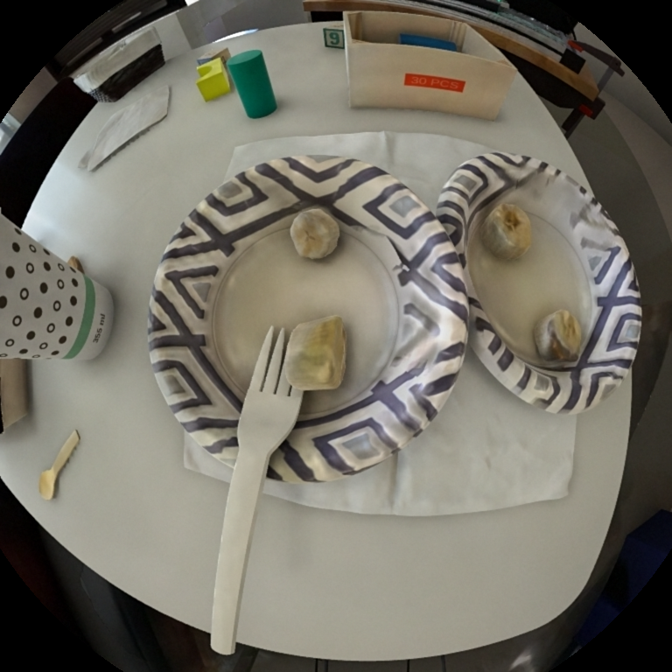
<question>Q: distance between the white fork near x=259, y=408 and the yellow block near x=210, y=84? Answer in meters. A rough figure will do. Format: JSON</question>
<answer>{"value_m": 0.31}</answer>
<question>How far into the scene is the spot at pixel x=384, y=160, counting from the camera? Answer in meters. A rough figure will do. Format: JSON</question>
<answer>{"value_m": 0.16}</answer>
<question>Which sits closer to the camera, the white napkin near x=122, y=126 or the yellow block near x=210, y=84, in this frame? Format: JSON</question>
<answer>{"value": "yellow block"}</answer>
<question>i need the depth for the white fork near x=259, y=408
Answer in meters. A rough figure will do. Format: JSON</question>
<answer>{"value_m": 0.12}</answer>
